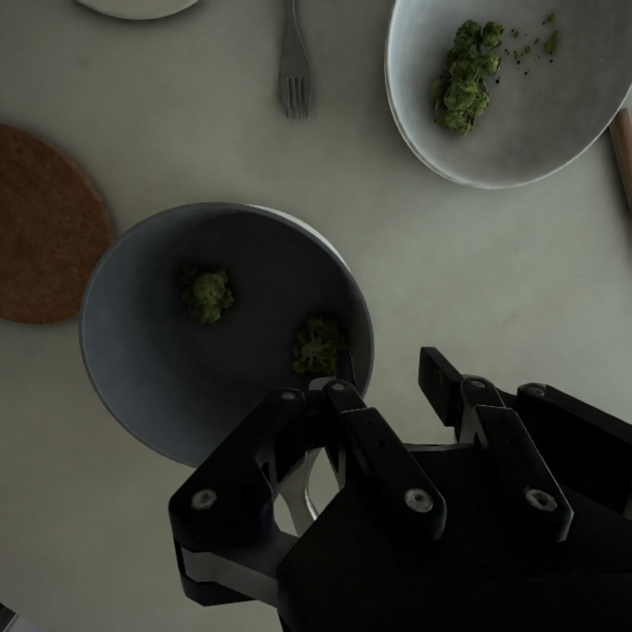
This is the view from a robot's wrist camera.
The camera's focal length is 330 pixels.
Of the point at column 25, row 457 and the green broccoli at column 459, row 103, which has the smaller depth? green broccoli at column 459, row 103
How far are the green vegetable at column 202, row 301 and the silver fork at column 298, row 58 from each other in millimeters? 218
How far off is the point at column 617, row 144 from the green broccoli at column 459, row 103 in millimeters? 160
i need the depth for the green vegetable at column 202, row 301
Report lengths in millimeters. 292
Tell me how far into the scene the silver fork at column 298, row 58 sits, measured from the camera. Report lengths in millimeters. 272
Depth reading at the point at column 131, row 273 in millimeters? 254
